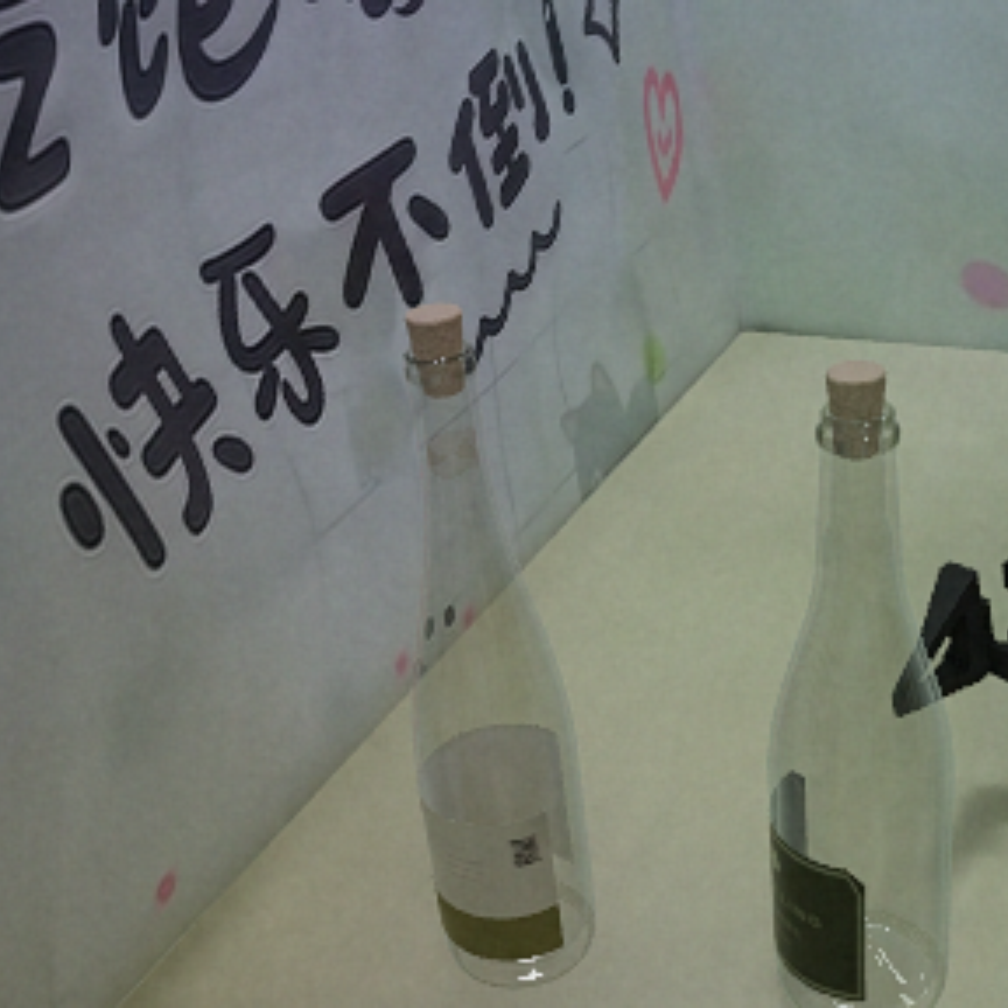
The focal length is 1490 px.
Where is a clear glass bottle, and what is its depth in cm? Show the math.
Position in the image: (848, 911)
Endpoints: (777, 703), (945, 703)
Size in pixels = 945 - 777 = 168 px
True size ≈ 6.7 cm
Distance from the camera = focal length · true size / size in pixels = 1490 · 6.7 / 168 = 59.4 cm
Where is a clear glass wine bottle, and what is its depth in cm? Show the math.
Position in the image: (519, 918)
Endpoints: (413, 674), (556, 656)
Size in pixels = √((556 - 413)² + (674 - 656)²) = 144 px
True size ≈ 6.2 cm
Distance from the camera = focal length · true size / size in pixels = 1490 · 6.2 / 144 = 64.2 cm
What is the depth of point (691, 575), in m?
1.036
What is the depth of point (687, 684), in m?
0.919
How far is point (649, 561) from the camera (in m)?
1.059
